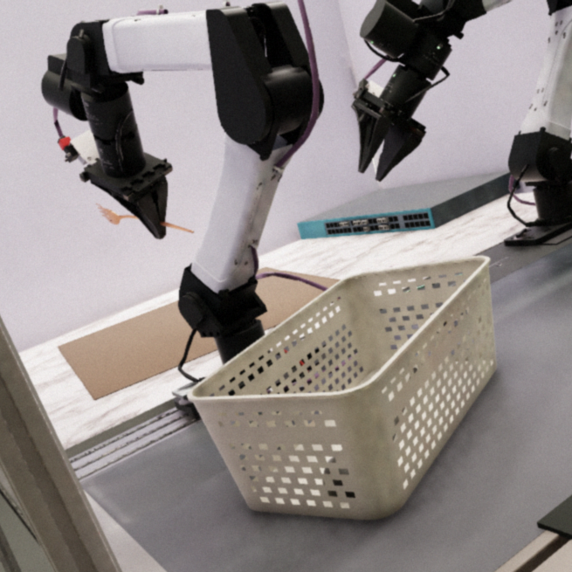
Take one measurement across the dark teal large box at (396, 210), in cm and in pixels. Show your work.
Real size ≈ 49.6 cm
Edge pixels: (297, 225), (507, 194)
Size in the image = √((507 − 297)² + (225 − 194)²) = 212 px
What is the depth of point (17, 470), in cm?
39.4
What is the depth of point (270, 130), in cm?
69.4
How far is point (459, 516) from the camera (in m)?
0.509
